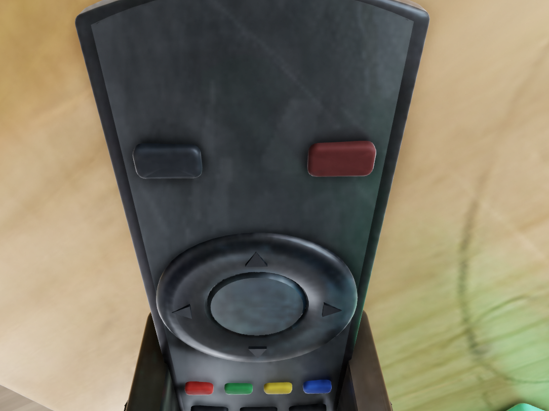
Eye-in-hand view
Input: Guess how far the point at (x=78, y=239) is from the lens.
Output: Approximately 109 millimetres
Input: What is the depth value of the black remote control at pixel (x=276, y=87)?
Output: Approximately 47 millimetres
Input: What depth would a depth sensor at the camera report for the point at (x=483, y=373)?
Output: Approximately 146 millimetres
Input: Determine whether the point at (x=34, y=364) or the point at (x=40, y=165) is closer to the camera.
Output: The point at (x=40, y=165)
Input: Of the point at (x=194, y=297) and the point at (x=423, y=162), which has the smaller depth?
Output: The point at (x=194, y=297)
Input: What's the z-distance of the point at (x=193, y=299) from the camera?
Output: Approximately 68 millimetres
